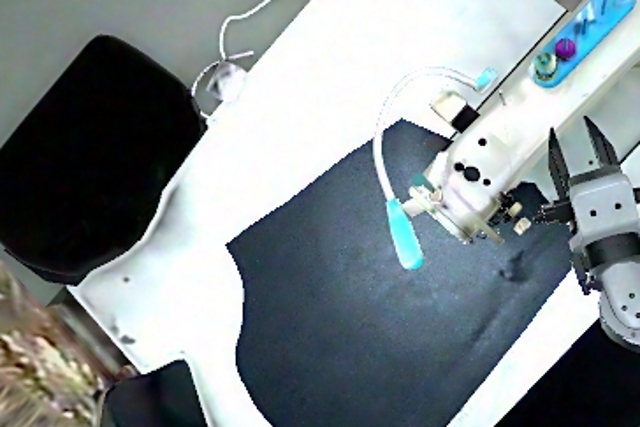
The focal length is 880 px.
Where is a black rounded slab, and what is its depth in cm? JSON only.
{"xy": [94, 143], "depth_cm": 121.7}
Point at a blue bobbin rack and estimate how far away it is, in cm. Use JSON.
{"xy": [609, 11], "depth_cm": 91.7}
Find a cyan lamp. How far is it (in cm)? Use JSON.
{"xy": [400, 238], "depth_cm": 98.1}
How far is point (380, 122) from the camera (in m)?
1.00
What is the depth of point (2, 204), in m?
1.26
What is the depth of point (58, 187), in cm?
123.0
